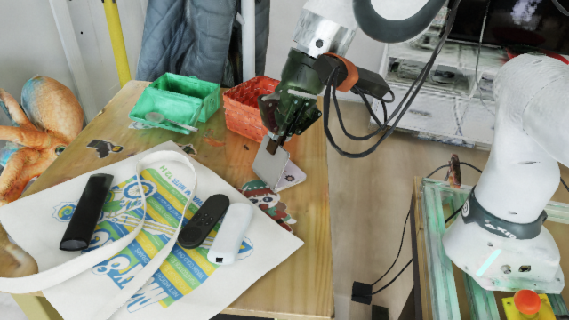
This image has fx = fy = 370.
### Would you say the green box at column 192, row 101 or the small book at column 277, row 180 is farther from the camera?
the green box

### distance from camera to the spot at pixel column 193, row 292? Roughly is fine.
approx. 47 centimeters

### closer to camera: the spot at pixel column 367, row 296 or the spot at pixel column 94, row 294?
the spot at pixel column 94, row 294

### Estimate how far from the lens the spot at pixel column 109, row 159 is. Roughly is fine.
approx. 68 centimeters

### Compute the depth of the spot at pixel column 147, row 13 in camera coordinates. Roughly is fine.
approx. 103 centimeters

